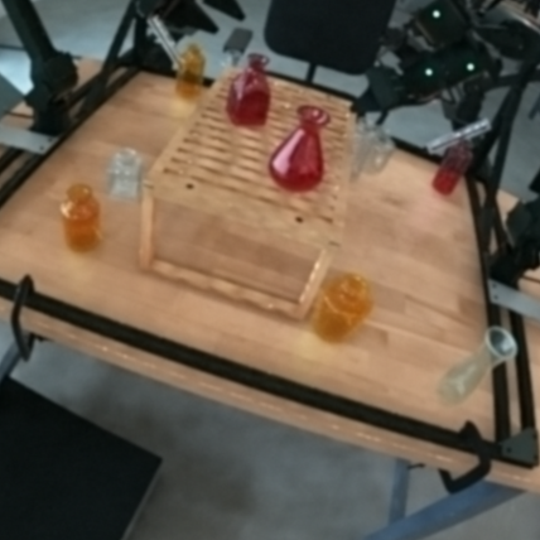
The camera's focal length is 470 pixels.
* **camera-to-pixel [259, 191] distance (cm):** 58.8
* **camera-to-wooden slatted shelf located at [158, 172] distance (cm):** 57.0
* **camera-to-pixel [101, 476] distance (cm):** 98.7
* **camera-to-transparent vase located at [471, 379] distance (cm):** 59.0
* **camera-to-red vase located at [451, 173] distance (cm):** 97.5
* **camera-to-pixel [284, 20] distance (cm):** 166.4
